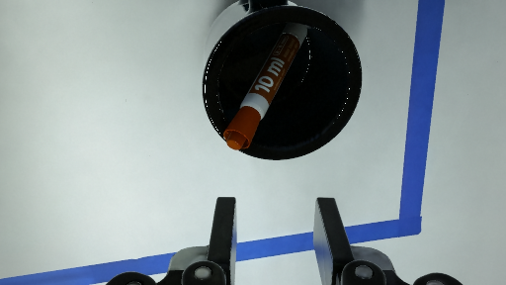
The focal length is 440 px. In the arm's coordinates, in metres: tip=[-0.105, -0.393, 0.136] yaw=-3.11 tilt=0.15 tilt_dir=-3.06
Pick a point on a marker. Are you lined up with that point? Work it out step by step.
Marker: at (295, 31)
Where the gripper would land: (224, 71)
Offset right in the picture ≈ 0.051 m
Offset up in the picture ≈ 0.034 m
Picture right, in the arm's axes = (cos(yaw), sin(yaw)) = (cos(-3.11), sin(-3.11)) = (-1.000, -0.032)
Picture up, in the arm's axes = (-sin(yaw), cos(yaw)) = (0.032, -1.000)
Move = offset right × picture right + offset up × picture up = 0.051 × (-1.000, -0.032) + 0.034 × (0.032, -1.000) = (-0.050, -0.036) m
Goal = tip + move = (-0.105, -0.393) + (-0.050, -0.036) = (-0.155, -0.429) m
Length of the move = √((-0.050)² + (-0.036)²) = 0.062 m
Lined up (within 0.02 m)? 0.062 ≥ 0.02, so no
